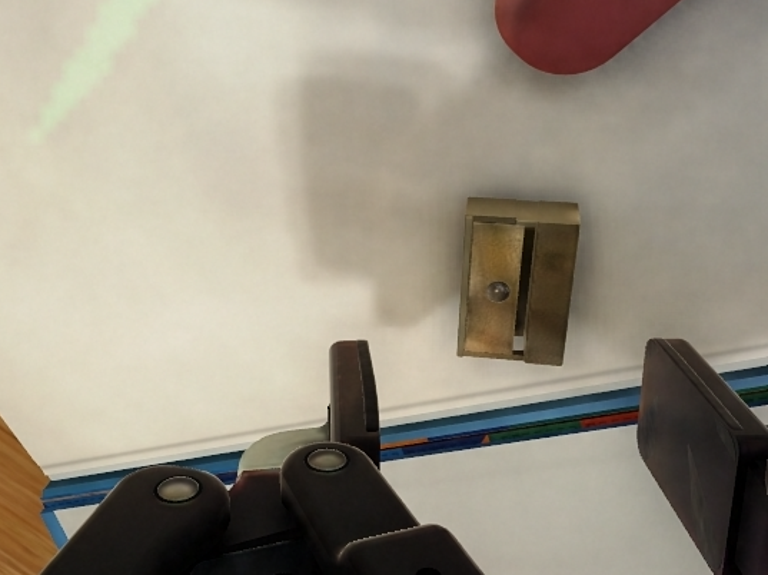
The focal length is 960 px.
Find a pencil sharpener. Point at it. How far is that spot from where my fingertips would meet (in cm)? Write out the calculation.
Where the fingertips would meet: at (500, 388), depth ≈ 16.8 cm
Pencil sharpener: at (494, 302), depth ≈ 17.6 cm
Ahead = object depth − fingertip depth = 17.6 − 16.8 = 0.8 cm
Right of the fingertips ≈ 0.0 cm
Down from the fingertips ≈ -1.4 cm
Straight-line distance = √(ahead² + right² + down²) = √(0.8² + 0.0² + (-1.4)²) = 1.6 cm
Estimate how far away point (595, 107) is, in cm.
16.0
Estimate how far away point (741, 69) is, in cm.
15.2
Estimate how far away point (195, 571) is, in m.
0.110
